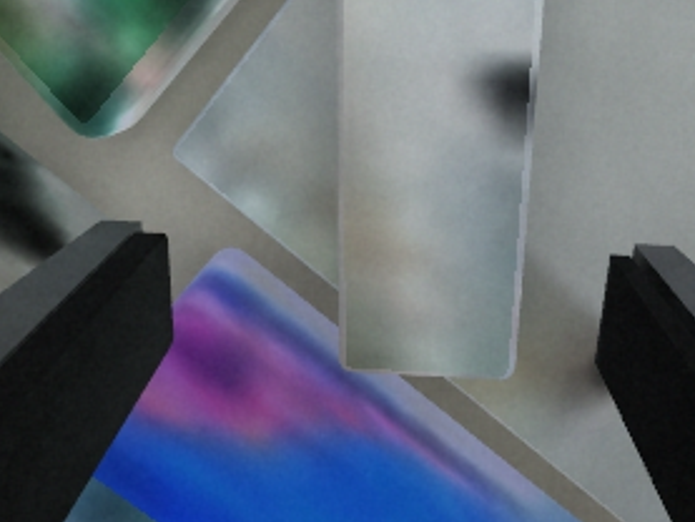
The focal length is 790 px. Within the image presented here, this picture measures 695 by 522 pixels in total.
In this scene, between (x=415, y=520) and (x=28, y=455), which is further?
(x=415, y=520)

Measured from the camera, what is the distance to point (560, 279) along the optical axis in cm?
16.5

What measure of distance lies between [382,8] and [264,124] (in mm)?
37

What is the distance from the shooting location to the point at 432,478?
0.515ft

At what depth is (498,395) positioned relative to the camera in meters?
0.176

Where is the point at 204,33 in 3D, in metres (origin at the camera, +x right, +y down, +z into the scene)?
(-0.028, -0.045, 0.157)

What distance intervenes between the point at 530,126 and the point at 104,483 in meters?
0.091

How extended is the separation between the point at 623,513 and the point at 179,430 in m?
0.116

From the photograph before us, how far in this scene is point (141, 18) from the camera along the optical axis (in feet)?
0.486

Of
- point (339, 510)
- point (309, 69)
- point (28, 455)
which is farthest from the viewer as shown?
point (309, 69)

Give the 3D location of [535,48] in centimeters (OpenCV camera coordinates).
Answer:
(3.3, -3.7, 13.6)

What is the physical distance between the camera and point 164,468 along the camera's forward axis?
4.31 inches

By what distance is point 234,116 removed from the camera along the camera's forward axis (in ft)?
0.533

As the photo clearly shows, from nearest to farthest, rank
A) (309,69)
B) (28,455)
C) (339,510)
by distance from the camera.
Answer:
(28,455) < (339,510) < (309,69)

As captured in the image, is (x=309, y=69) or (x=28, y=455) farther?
(x=309, y=69)

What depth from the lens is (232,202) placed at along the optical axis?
0.554 feet

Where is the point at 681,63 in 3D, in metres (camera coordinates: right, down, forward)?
(0.064, -0.038, 0.148)

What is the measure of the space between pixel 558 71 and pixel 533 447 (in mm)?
85

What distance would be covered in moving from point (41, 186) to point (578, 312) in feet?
0.382

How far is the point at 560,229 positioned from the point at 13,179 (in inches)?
4.41

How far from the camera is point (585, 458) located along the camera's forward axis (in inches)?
7.04

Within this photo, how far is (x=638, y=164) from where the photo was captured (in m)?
0.155
